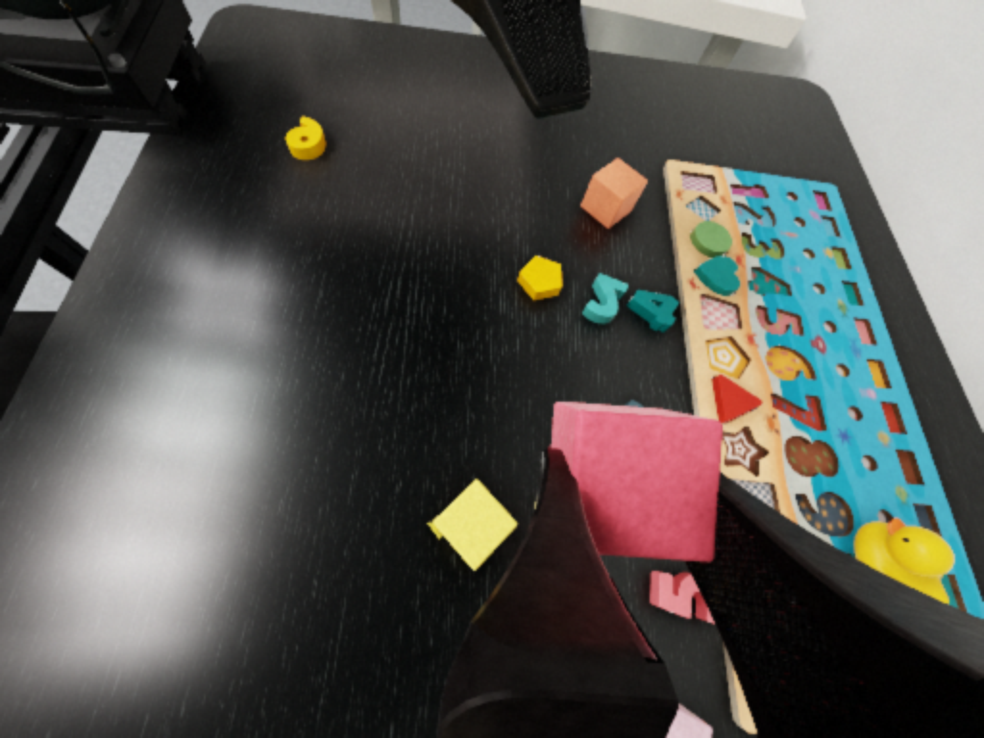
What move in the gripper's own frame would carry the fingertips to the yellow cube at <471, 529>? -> The TCP reaches the yellow cube at <471, 529> after a tool-frame translation of 5.0 cm to the left, 9.1 cm down and 7.4 cm forward.
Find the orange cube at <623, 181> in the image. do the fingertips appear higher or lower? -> The fingertips are lower in the image.
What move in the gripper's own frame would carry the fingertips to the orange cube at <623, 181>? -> The TCP reaches the orange cube at <623, 181> after a tool-frame translation of 6.7 cm to the right, 9.2 cm up and 27.7 cm forward.
